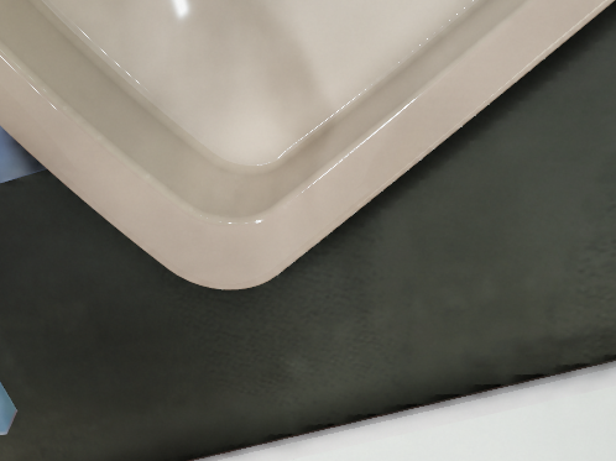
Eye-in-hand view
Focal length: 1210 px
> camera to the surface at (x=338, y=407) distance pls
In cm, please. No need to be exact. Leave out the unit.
23
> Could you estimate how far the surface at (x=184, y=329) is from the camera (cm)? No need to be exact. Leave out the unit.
24
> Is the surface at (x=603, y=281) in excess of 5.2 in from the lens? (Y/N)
Y
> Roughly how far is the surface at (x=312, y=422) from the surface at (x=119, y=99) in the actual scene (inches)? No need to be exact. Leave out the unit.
3
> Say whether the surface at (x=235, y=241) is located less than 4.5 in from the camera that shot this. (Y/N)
N
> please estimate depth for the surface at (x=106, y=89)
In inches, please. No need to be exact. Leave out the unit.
9
